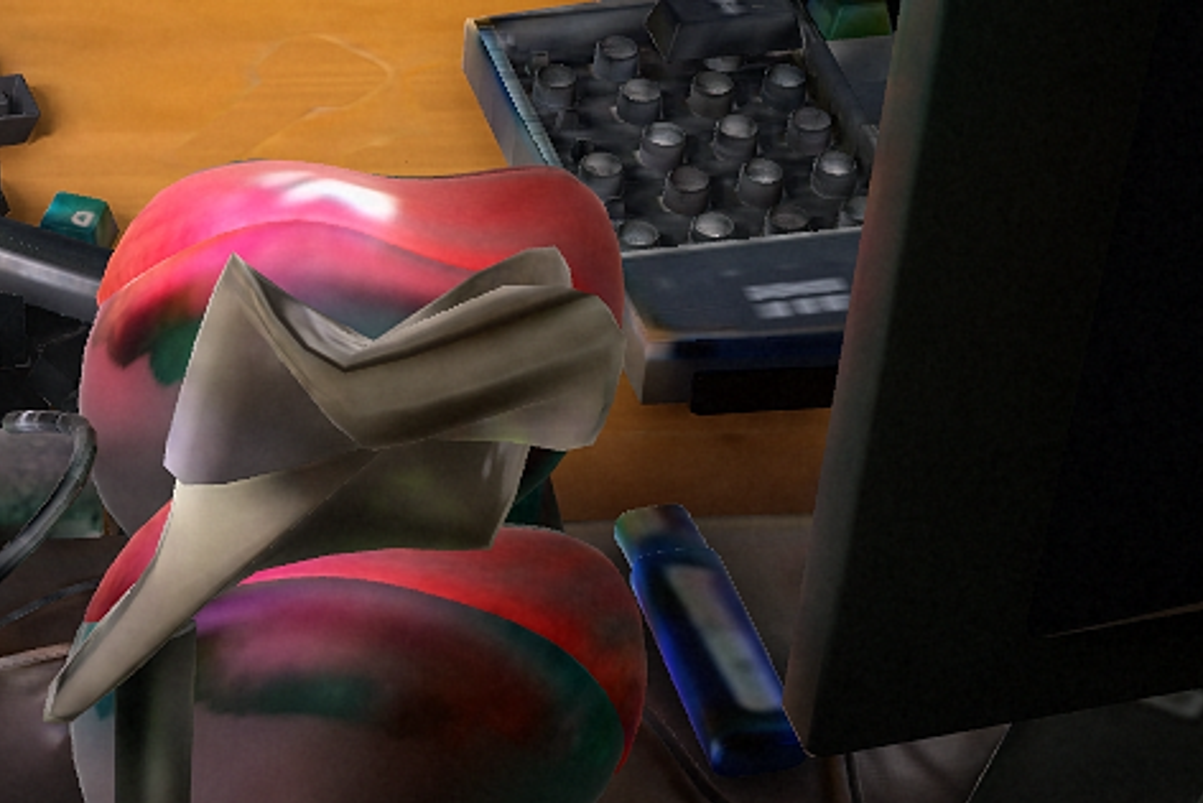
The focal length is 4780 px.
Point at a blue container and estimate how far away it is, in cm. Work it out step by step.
Position in the image: (740, 745)
Edges: (664, 660), (751, 622)
Size in pixels = √((751 − 664)² + (660 − 622)²) = 95 px
Real size ≈ 2.1 cm
Depth = focal length × real size ÷ size in pixels = 4780 × 2.1 ÷ 95 = 105.7 cm
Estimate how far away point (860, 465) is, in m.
0.869
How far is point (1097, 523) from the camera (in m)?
0.894
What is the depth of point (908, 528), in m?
0.884
